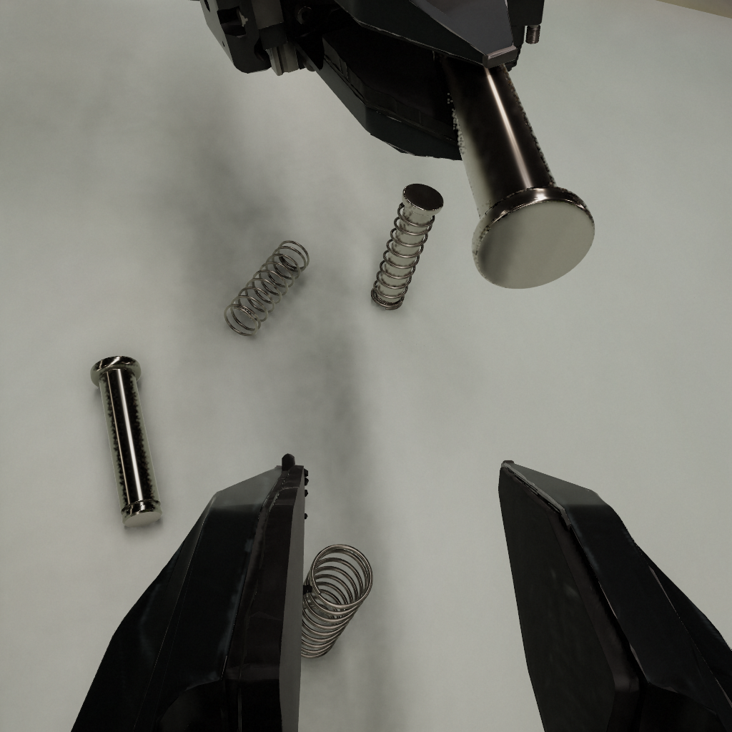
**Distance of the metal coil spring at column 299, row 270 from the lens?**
269mm

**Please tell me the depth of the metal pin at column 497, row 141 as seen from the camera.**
92mm

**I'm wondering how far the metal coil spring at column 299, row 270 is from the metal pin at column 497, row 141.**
184mm

